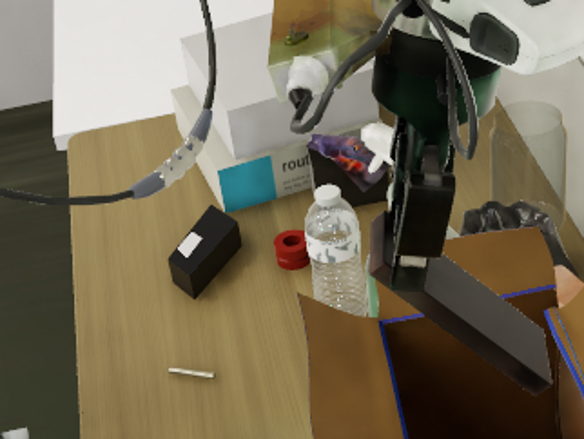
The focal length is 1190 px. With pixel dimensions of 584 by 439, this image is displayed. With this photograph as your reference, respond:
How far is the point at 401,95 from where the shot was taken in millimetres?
706

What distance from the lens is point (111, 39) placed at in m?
2.164

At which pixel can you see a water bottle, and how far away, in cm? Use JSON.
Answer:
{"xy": [334, 263], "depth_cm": 137.1}

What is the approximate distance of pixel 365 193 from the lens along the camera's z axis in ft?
5.351

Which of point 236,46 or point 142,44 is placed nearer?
point 236,46

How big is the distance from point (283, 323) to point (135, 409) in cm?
21.6

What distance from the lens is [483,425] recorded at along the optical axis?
117.0 centimetres

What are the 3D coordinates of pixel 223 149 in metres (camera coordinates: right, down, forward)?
(-0.095, -0.097, 1.668)

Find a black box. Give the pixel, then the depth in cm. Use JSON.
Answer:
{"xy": [189, 271], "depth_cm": 150.3}

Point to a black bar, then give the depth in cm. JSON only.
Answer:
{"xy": [505, 341], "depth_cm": 81.6}

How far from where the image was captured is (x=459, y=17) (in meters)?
0.656

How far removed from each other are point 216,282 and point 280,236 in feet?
0.333

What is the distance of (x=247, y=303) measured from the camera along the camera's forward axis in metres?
1.500

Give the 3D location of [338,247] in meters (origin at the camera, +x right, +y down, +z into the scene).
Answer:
(0.052, 0.032, 1.355)

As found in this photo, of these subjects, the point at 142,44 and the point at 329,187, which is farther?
the point at 142,44

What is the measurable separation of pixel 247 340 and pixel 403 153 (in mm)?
738

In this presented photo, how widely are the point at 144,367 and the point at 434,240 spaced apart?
770mm

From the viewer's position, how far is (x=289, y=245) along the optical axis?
1.564m

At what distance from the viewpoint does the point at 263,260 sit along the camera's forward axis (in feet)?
5.149

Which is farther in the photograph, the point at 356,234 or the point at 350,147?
the point at 350,147
